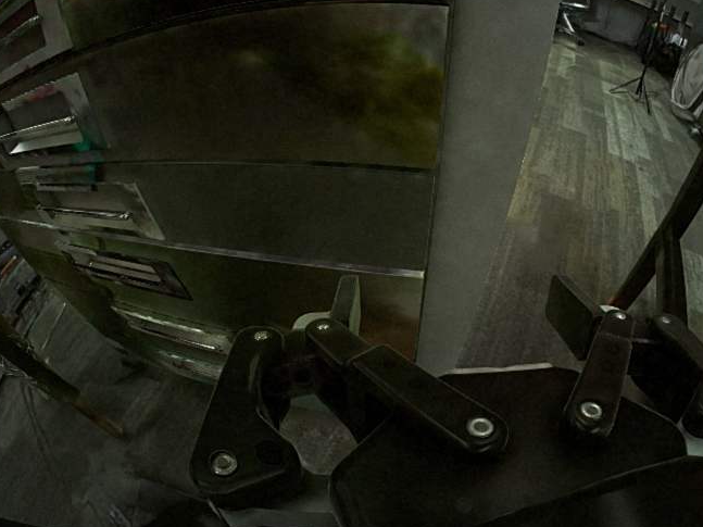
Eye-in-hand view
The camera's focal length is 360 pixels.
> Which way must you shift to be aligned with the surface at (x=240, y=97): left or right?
left
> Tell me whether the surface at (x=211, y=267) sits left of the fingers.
yes
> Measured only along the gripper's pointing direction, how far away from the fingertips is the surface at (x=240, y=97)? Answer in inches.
roughly 0.7 in
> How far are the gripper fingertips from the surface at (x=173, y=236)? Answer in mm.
roughly 212 mm
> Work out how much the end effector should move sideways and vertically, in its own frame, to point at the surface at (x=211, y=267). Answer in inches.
6.8 in left; 1.2 in down
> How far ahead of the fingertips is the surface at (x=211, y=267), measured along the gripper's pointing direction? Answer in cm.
roughly 9.1 cm
